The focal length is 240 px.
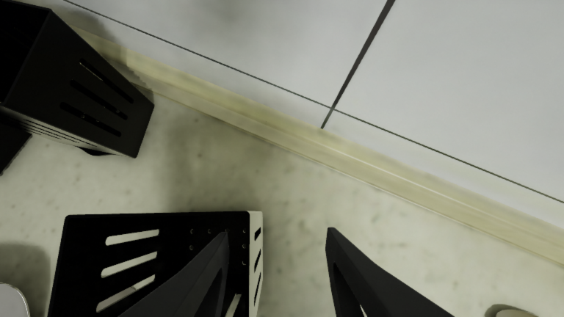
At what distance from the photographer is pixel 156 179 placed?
0.779 ft

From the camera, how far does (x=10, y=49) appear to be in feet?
0.602

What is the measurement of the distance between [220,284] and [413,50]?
12.0 cm

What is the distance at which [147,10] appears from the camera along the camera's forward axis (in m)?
0.144

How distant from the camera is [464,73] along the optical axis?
3.66 inches

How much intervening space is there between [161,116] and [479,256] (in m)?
0.348

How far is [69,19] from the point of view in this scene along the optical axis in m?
0.207

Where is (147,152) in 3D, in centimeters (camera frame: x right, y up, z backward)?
(-13.7, 0.6, -24.3)

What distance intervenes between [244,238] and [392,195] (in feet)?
0.497

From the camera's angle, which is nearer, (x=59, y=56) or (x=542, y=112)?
(x=542, y=112)

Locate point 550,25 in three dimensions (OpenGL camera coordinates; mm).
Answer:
(76, 38, -67)

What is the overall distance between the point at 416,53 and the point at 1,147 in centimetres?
34.3

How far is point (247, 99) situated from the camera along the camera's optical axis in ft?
0.675

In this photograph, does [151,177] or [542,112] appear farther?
[151,177]

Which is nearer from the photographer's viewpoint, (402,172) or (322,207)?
(402,172)

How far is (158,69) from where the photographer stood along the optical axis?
8.26 inches

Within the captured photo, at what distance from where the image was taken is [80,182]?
235 mm

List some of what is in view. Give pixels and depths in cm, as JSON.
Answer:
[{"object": "black utensil holder", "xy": [44, 110], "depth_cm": 14.0}]
